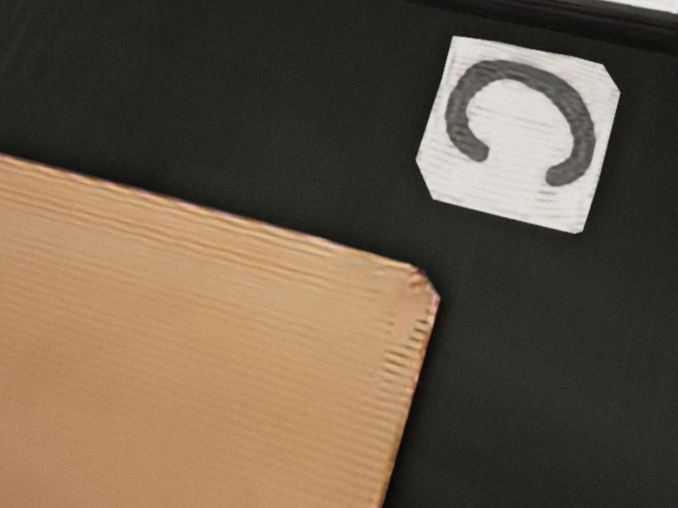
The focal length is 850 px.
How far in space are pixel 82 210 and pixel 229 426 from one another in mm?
94

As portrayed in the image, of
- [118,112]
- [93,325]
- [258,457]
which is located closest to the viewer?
[258,457]

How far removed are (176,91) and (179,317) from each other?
3.37 inches

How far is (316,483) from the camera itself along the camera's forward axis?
0.266m

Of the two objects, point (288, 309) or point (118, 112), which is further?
point (118, 112)

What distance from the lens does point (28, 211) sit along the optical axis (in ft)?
1.015

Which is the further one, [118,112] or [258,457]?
[118,112]

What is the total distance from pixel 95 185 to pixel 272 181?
6.4cm

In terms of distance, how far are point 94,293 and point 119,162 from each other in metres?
0.050

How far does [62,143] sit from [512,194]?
0.166 m

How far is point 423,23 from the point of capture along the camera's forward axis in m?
0.300

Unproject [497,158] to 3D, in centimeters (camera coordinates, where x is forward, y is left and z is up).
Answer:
(28.1, -5.3, 3.2)

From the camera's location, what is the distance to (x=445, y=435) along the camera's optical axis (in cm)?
26.6

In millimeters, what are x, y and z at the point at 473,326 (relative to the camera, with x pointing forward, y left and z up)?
(272, -44, -23)

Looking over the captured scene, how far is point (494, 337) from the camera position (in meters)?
0.269

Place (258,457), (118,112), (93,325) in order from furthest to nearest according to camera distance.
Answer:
(118,112), (93,325), (258,457)

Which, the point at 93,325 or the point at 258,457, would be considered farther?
the point at 93,325

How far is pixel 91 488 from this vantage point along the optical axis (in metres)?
0.280

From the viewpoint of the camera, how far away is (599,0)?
288 mm

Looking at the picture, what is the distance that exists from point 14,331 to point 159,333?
53mm

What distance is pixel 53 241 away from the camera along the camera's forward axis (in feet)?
0.999

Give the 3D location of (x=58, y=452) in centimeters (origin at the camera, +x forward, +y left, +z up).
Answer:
(28.6, 9.2, -6.5)

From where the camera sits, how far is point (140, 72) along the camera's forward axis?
320 millimetres
